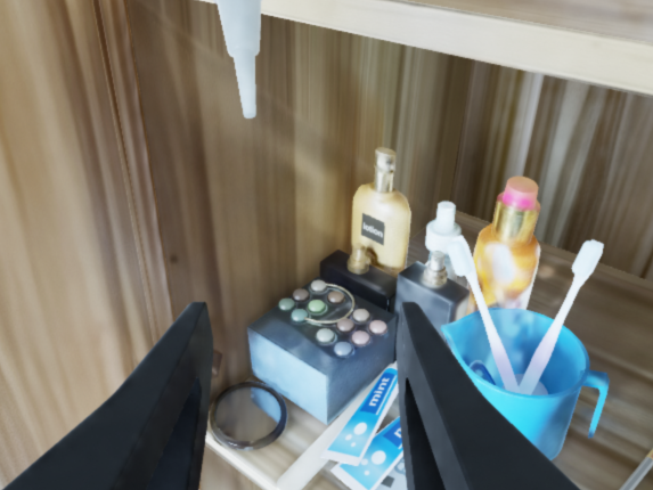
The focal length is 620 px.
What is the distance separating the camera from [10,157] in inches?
13.37

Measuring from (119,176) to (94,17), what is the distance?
0.098 meters

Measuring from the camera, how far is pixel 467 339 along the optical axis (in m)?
0.535

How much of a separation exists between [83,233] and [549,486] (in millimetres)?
370

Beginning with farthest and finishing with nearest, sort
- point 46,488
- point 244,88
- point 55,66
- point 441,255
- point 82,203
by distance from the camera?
point 441,255, point 82,203, point 55,66, point 244,88, point 46,488

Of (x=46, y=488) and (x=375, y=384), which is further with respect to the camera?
(x=375, y=384)

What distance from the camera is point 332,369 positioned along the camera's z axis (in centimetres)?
52.8

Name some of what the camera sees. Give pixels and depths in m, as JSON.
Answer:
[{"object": "small white glue tube", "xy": [246, 10], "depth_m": 0.146}, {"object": "blue-grey box", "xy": [313, 341], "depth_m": 0.558}, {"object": "gold lotion bottle", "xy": [380, 231], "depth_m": 0.603}, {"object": "blue toothpaste tube", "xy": [360, 425], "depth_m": 0.535}, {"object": "orange bottle", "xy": [503, 269], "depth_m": 0.519}, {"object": "round black mirror", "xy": [252, 429], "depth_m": 0.547}]

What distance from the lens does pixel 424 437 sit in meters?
0.114

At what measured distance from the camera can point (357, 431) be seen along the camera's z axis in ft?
1.741

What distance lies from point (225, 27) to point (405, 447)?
0.338 feet

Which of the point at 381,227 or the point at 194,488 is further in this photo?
the point at 381,227

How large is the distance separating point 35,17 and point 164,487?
0.955ft

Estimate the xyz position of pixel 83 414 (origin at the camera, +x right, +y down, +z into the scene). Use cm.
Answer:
(-18.1, 12.6, 45.8)

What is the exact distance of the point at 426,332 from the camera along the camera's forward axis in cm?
11.0

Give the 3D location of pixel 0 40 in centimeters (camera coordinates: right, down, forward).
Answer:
(-16.5, -10.3, 31.1)

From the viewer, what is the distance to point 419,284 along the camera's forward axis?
0.557 metres

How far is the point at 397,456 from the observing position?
0.518 m
